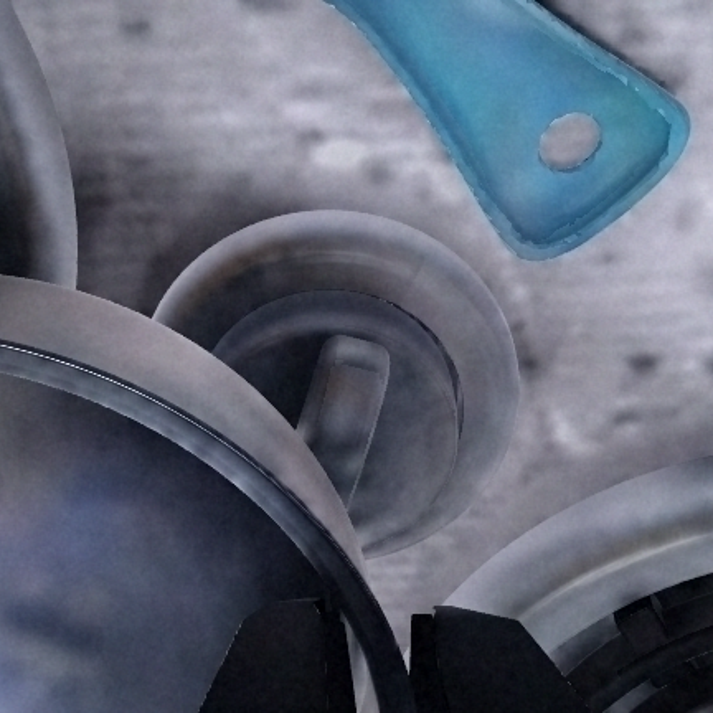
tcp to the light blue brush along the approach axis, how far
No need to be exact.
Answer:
0.05 meters
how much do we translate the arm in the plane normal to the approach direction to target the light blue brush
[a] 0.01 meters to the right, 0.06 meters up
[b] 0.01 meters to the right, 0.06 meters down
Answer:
a
